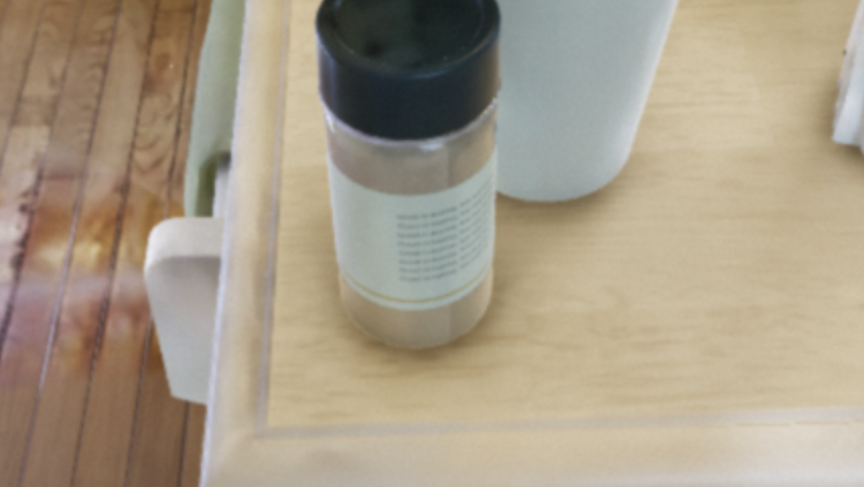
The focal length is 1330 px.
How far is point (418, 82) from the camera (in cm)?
29.9
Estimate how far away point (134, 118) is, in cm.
180.2
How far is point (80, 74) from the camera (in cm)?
187.5
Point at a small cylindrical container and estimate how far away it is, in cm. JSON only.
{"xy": [398, 76], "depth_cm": 29.9}
